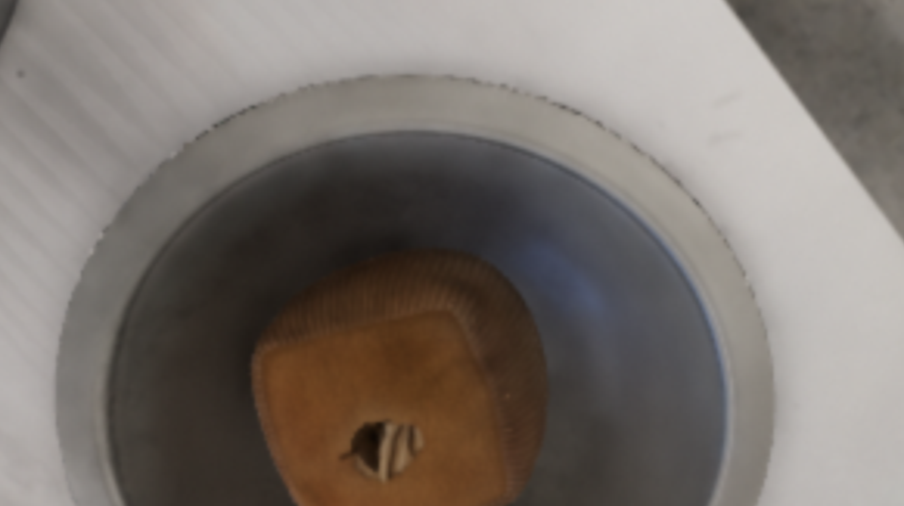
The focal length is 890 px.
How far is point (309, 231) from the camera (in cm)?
23.4
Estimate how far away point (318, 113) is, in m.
0.178
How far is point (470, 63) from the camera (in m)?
0.179
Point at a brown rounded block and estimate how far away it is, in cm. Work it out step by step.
Position in the image: (414, 389)
Edges: (264, 434), (543, 354)
Apparent size = sqrt((543 - 264)**2 + (434 - 354)**2) = 290 px
Actual size ~ 7.4 cm
Depth = focal length * actual size / apparent size = 890 * 7.4 / 290 = 22.7 cm
